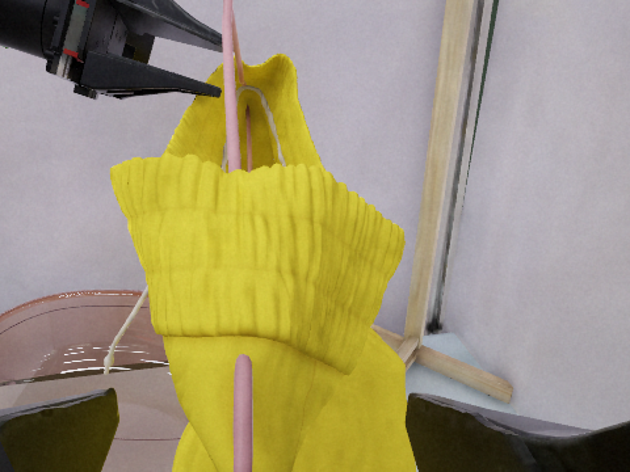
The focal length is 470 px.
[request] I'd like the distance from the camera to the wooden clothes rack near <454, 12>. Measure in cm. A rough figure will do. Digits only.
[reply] 48
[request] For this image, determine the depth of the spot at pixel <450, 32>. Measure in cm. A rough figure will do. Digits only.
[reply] 49
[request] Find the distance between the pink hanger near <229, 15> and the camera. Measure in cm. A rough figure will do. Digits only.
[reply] 19
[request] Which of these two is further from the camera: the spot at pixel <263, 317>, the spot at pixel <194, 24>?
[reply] spot at pixel <194, 24>
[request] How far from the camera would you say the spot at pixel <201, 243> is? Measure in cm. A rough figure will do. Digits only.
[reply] 12
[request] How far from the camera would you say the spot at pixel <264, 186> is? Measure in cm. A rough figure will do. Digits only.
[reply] 13
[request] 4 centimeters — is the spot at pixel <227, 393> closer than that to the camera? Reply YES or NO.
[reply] NO
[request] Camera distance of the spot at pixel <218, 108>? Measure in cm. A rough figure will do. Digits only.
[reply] 33
